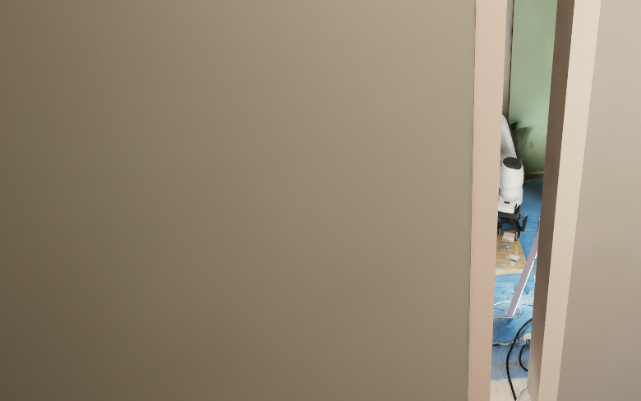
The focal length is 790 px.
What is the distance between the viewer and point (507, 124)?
298.6 centimetres

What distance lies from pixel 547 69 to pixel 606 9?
5.151 feet

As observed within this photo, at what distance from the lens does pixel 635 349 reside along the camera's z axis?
7.475 feet

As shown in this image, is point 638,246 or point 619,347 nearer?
point 638,246

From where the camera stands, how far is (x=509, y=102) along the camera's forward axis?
10.925 feet

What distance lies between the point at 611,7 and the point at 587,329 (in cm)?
94.7

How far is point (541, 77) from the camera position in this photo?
3.265 metres

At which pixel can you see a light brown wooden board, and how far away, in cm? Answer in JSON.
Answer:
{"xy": [501, 252], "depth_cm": 307.4}

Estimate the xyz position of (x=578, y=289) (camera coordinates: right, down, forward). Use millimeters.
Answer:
(705, 242, 2153)

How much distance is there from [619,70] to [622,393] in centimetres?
107.7

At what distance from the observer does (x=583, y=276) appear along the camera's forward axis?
2127 mm

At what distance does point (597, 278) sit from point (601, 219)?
0.197 meters

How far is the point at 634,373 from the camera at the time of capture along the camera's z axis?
233.2 centimetres

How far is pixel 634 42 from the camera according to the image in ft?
5.754

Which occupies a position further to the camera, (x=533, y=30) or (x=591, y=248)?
(x=533, y=30)

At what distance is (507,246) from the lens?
10.158 feet

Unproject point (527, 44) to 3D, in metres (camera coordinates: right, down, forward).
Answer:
(0.838, -0.628, 3.185)

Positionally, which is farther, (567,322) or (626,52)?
(567,322)
